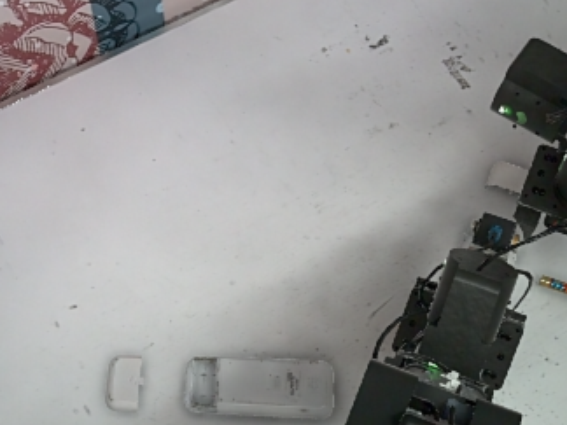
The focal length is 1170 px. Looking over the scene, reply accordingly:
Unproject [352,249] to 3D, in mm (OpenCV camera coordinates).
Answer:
(69, 37, 1178)

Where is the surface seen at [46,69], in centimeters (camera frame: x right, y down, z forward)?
(-26.9, -16.3, 131.6)

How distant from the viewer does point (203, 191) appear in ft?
3.96

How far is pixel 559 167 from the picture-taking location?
1.06 meters

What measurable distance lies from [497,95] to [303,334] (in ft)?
0.99

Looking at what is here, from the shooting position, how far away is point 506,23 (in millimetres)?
1343

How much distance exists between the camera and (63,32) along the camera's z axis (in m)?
1.29

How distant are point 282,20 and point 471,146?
0.26 metres

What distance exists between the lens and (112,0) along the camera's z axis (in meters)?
1.30

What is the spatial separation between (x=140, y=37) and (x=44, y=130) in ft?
0.56

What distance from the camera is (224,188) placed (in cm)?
121.2

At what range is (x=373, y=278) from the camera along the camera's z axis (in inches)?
45.70

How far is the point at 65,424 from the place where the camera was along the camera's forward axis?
1066mm

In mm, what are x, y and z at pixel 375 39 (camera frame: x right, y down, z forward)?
(102, -194, 1325)

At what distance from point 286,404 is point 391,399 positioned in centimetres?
41.1

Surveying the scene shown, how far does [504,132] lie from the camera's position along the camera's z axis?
1262 millimetres
